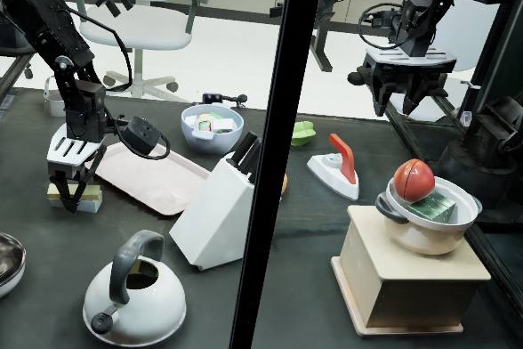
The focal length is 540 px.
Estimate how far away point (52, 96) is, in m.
1.099
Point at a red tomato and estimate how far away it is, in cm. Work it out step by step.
Pixel: (421, 175)
Opposite edges: (395, 193), (430, 169)
Size in pixels = sqrt((430 - 395)**2 + (193 - 169)**2) = 42 px
Real size ~ 5.3 cm
Distance = focal length * real size / size in pixels = 540 * 5.3 / 42 = 68.1 cm
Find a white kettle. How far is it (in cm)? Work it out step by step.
Pixel: (156, 312)
Opposite edges: (82, 314), (177, 278)
Size in pixels = sqrt((177 - 82)**2 + (314 - 278)**2) = 102 px
Real size ~ 11.9 cm
Distance = focal length * real size / size in pixels = 540 * 11.9 / 102 = 63.0 cm
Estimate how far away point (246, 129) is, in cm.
114.2
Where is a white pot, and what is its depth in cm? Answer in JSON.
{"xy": [410, 235], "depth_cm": 68.3}
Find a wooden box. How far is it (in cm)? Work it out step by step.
Pixel: (384, 307)
Opposite edges: (331, 259), (468, 306)
Size in pixels = sqrt((468 - 331)**2 + (306 - 259)**2) = 145 px
Real size ~ 20.1 cm
Distance = focal length * real size / size in pixels = 540 * 20.1 / 145 = 74.9 cm
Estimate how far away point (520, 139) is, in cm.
90.4
